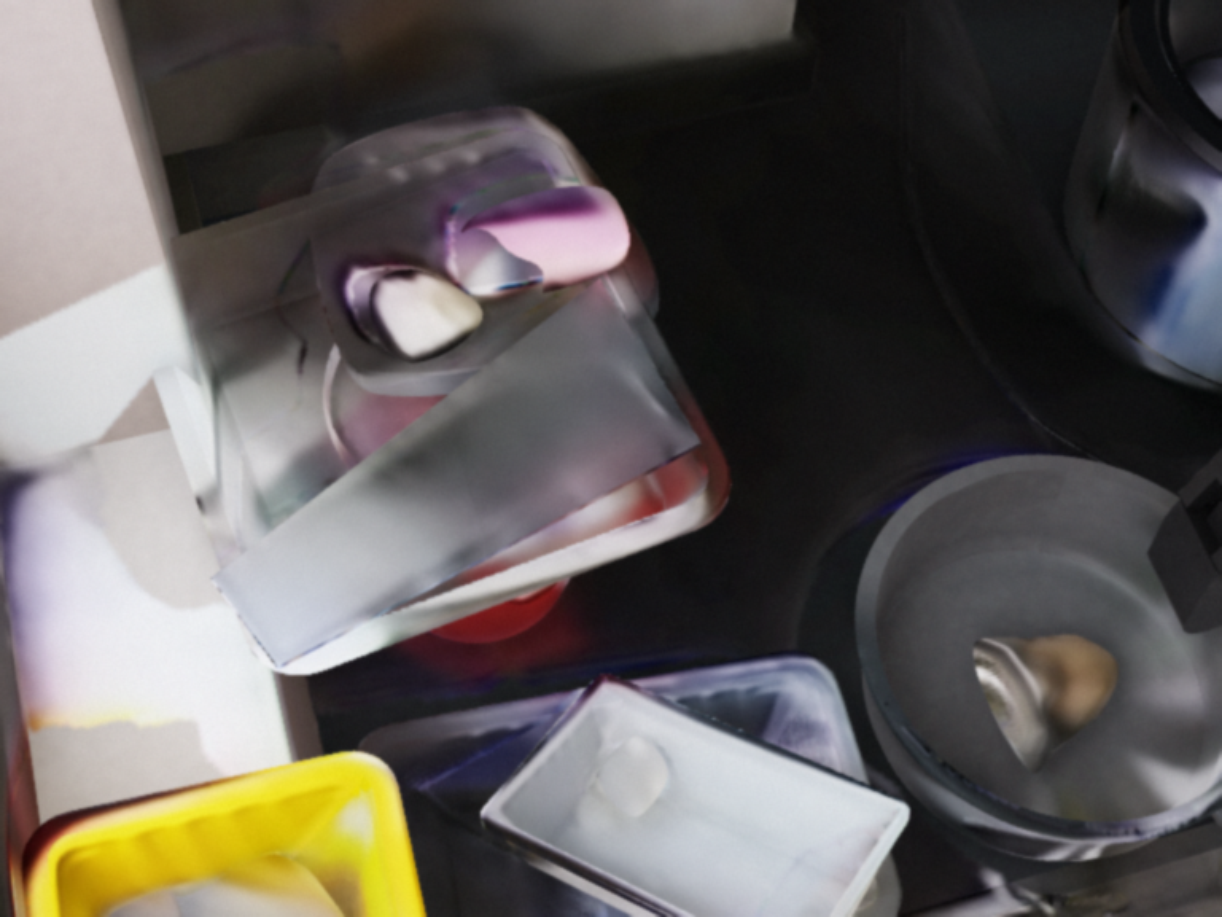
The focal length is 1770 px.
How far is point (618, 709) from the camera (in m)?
0.781
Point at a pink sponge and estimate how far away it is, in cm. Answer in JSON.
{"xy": [554, 241], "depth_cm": 73.3}
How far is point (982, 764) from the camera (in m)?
0.821
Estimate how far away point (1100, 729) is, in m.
0.832
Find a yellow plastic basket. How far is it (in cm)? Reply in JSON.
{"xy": [121, 842], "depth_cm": 59.0}
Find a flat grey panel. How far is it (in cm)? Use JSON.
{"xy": [481, 473], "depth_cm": 67.5}
